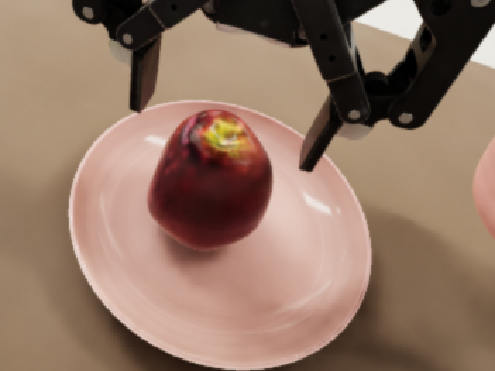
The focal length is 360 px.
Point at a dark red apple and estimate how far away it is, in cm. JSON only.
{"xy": [216, 167], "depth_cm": 18.3}
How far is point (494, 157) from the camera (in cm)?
20.4
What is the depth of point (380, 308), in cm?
23.5
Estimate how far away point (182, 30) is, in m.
0.443
